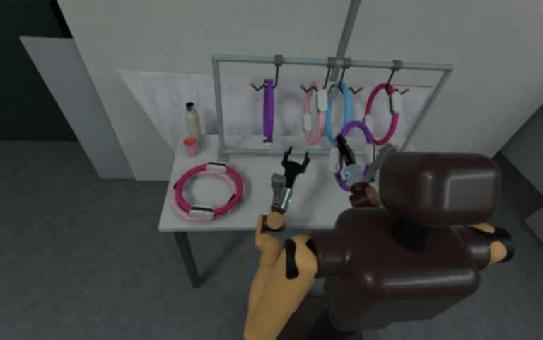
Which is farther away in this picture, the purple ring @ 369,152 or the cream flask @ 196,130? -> The cream flask.
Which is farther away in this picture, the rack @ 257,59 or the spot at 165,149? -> The spot at 165,149.
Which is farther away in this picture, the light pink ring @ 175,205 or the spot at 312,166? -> The spot at 312,166.
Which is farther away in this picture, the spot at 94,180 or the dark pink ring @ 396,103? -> The spot at 94,180.
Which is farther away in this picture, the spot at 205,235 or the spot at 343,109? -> The spot at 205,235.
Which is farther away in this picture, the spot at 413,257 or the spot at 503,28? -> The spot at 503,28.
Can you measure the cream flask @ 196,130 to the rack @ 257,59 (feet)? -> 1.7 ft.
